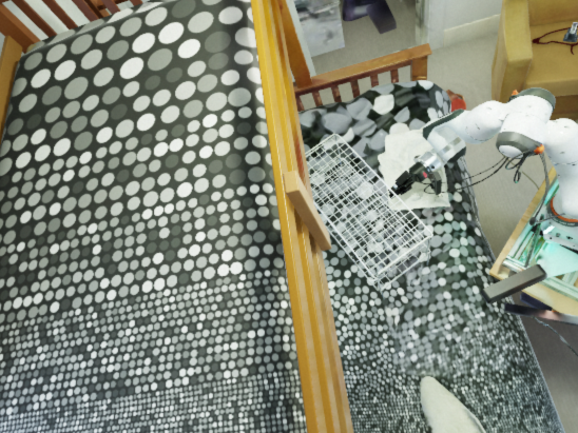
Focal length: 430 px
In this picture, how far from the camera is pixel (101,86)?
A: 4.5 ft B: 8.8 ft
A: 4.5 ft

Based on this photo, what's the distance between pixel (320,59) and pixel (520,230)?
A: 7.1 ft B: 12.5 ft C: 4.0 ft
A: 7.1 ft

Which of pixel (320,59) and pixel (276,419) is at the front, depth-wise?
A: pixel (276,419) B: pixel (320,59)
A: pixel (276,419)

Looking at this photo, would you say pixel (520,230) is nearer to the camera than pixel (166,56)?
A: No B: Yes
A: No

